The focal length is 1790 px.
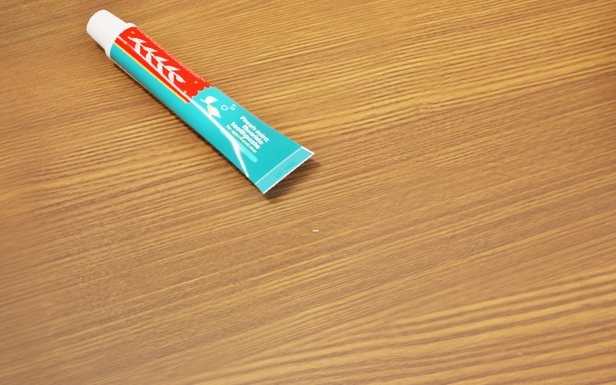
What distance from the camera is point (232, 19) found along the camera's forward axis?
0.974 meters

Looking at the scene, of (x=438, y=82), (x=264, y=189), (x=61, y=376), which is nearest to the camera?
(x=61, y=376)

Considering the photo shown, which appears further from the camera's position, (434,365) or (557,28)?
(557,28)

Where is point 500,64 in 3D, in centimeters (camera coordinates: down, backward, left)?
(-6.8, -95.5, -10.3)

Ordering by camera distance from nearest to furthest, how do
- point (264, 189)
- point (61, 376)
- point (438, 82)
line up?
point (61, 376)
point (264, 189)
point (438, 82)

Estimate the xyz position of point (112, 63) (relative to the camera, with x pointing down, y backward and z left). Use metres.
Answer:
(-0.069, -0.953, 0.104)

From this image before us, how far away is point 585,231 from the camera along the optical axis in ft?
2.909

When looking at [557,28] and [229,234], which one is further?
[557,28]

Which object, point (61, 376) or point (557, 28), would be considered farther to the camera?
point (557, 28)

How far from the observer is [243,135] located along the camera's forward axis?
2.962 feet

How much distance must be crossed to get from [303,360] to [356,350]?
25 mm

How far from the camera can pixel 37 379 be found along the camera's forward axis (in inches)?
32.65

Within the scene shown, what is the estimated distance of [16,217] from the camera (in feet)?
2.913

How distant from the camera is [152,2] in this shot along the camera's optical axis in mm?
981

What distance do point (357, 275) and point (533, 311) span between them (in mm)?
87

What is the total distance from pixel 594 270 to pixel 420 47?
0.167 metres

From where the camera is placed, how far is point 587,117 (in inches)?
36.74

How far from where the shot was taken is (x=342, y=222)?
888 mm

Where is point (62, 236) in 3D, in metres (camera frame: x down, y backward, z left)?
(0.022, -0.881, 0.121)

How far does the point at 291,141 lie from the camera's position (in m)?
0.907

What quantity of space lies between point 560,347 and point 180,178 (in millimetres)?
209

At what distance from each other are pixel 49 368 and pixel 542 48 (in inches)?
12.65

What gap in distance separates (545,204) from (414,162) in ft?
0.228
